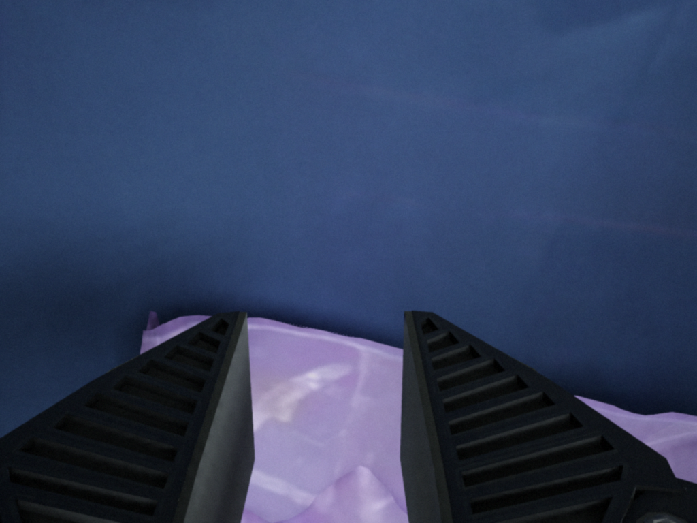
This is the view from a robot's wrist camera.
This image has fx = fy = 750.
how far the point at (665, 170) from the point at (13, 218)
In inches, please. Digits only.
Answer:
6.6
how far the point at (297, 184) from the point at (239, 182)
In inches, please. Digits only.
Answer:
0.6
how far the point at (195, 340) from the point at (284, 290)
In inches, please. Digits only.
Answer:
3.6
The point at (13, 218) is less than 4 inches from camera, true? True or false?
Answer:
false
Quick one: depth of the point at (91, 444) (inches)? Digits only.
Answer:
3.3
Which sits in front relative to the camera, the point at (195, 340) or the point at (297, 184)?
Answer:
point at (195, 340)
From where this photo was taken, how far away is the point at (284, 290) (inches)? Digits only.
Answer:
7.8
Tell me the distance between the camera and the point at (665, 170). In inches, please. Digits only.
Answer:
8.0
